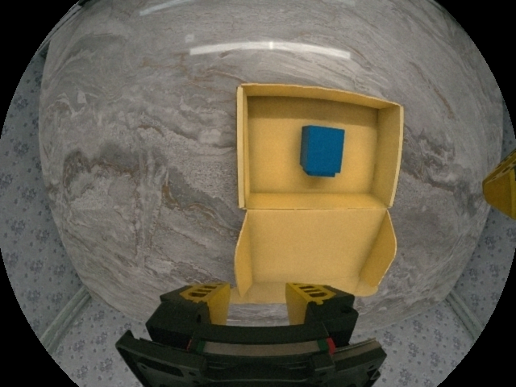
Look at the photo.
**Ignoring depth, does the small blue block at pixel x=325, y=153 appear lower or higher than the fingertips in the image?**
In the image, the small blue block at pixel x=325, y=153 appears higher than the fingertips.

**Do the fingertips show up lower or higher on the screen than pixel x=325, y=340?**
In the picture, the fingertips appear higher than pixel x=325, y=340.

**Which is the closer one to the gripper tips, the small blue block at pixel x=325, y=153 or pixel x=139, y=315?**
The small blue block at pixel x=325, y=153 is nearest.

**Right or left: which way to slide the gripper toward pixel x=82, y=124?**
For pixel x=82, y=124, it's left.

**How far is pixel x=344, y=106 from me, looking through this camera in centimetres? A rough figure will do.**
Estimated at 16 cm.

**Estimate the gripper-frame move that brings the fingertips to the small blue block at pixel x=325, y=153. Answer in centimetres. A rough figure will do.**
In the end effector's own frame, reaching the small blue block at pixel x=325, y=153 takes a move of 6 cm right, 11 cm up and 1 cm forward.

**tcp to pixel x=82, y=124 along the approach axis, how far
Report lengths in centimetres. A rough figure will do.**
About 4 cm, forward only.

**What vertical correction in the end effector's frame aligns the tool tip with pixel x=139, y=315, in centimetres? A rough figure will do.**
The up/down move of the end effector in its own frame that lines it up with pixel x=139, y=315 is 23 cm down.

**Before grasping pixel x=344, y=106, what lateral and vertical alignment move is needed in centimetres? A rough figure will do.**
Move the gripper 9 cm right and 17 cm up.

